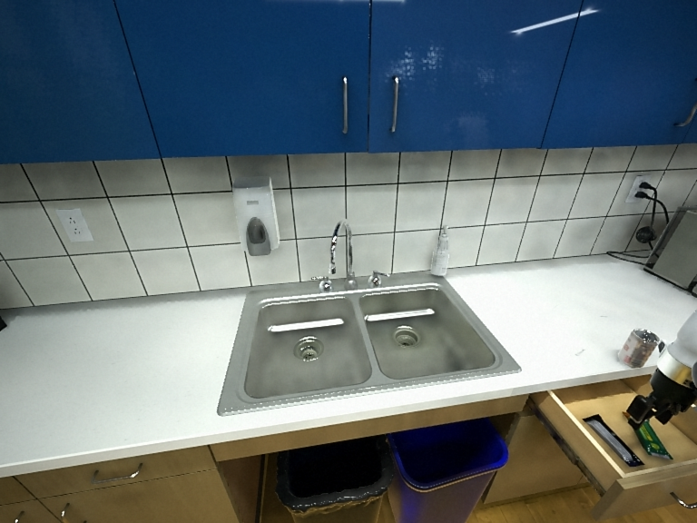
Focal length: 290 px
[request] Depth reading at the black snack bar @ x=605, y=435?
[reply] 81 centimeters
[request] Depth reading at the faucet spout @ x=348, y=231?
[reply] 108 centimeters
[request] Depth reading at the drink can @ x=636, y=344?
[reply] 81 centimeters
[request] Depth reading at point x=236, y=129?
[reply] 63 centimeters
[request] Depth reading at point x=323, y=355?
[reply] 107 centimeters
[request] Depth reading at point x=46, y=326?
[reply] 102 centimeters
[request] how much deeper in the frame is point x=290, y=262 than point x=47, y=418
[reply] 49 centimeters
